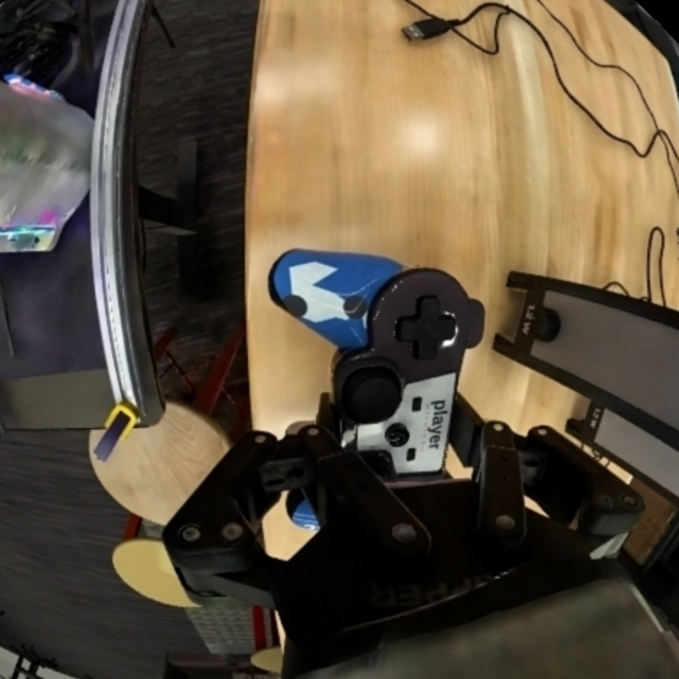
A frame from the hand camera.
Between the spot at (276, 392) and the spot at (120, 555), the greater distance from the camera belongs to the spot at (120, 555).
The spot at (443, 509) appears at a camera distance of 8cm.
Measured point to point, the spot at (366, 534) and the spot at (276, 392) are 17cm apart.
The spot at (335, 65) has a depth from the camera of 17cm.
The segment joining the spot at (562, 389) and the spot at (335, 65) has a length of 34cm.
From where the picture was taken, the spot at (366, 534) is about 7cm away.
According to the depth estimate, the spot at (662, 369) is 11cm from the camera.
